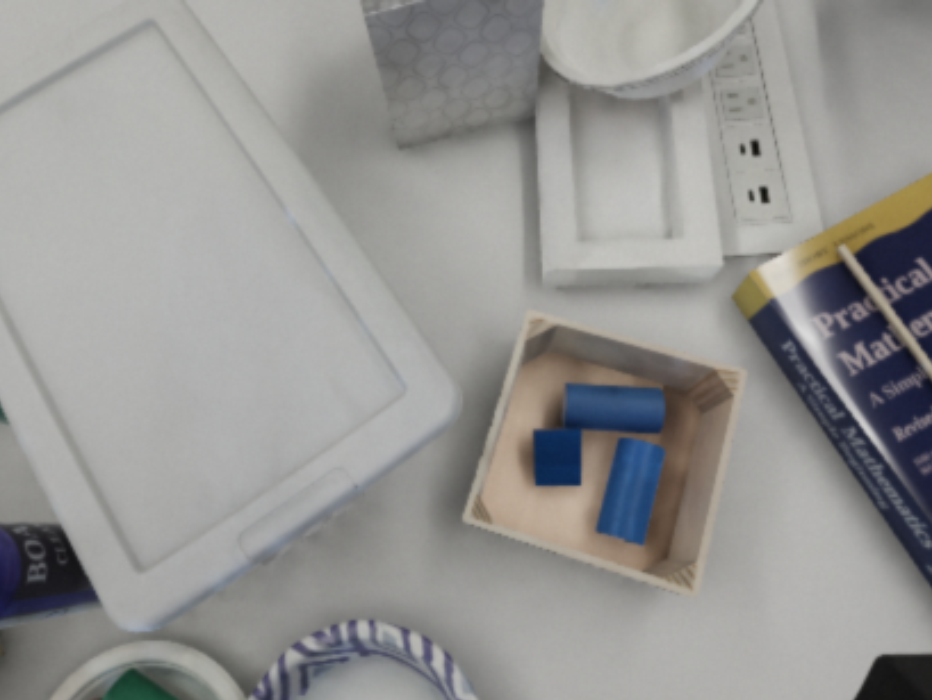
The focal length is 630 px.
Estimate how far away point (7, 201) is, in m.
0.362
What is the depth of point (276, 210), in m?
0.349
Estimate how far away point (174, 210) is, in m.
0.353
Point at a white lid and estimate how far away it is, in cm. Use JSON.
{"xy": [153, 413], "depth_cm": 32.5}
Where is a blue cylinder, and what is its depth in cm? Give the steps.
Location: (632, 516)
Edges: (618, 539), (643, 440)
Span in pixels = √((643 - 618)² + (539 - 440)²) = 102 px
Physical span ≈ 6.1 cm
Distance from the camera = focal length · physical span / span in pixels = 630 · 6.1 / 102 = 37.7 cm
